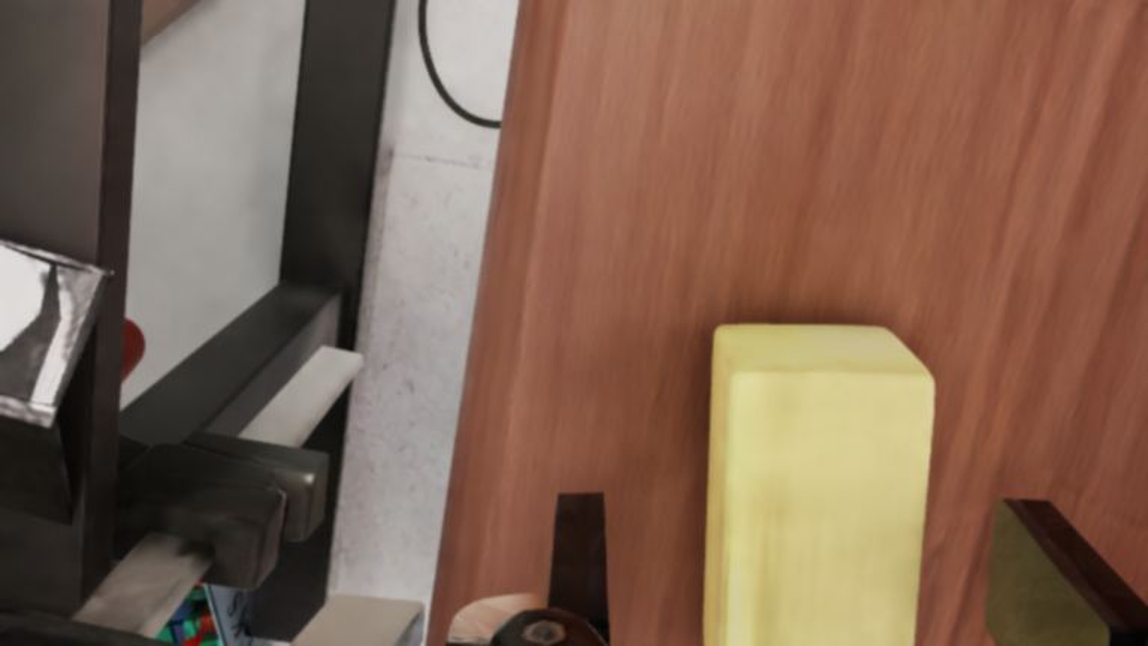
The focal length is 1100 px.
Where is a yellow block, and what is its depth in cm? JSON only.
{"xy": [787, 465], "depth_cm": 16.0}
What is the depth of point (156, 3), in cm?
86.8
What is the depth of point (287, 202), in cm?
88.6
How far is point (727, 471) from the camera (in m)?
0.161
